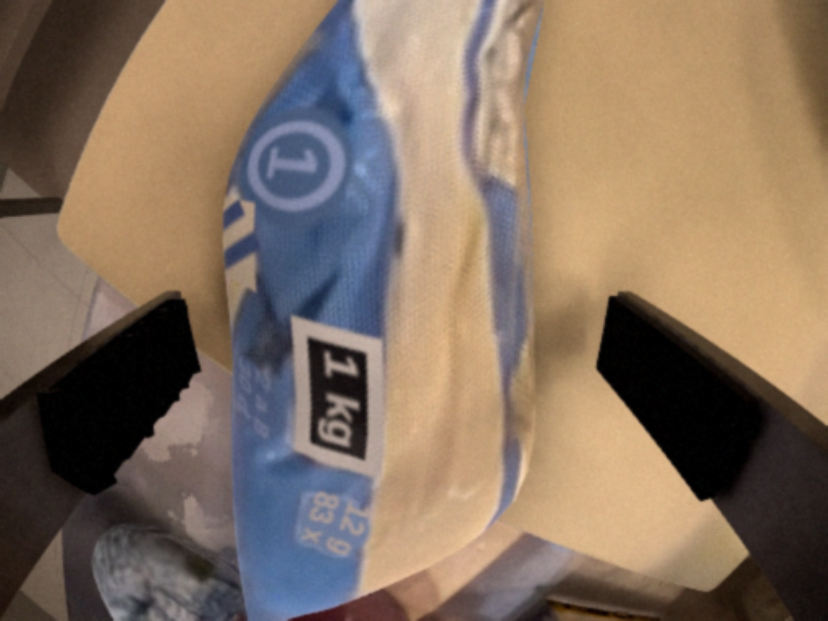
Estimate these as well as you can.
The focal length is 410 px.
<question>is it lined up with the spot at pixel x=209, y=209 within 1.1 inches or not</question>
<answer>no</answer>
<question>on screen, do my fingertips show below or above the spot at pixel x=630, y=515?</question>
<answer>above</answer>
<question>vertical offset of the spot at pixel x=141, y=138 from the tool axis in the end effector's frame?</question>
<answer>up by 2.0 inches</answer>
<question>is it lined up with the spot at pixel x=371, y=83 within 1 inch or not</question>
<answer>no</answer>
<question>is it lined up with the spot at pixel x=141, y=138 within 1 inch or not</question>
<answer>no</answer>
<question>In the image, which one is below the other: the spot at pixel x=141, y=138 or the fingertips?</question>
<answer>the fingertips</answer>
